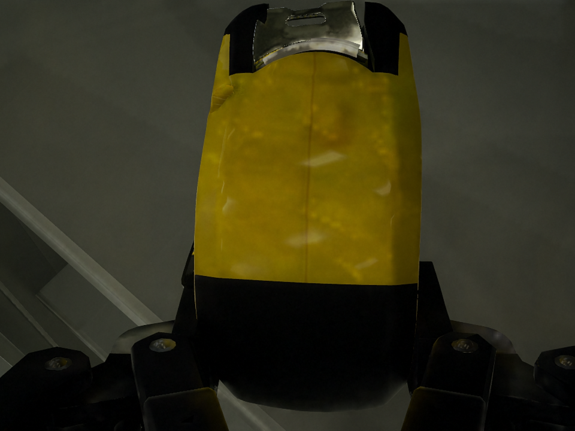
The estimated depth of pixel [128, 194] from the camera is thirty centimetres.
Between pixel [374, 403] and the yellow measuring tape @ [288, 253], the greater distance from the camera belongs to pixel [374, 403].
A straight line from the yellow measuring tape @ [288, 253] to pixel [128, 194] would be fourteen centimetres long.
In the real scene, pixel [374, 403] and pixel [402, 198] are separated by five centimetres, point to point.
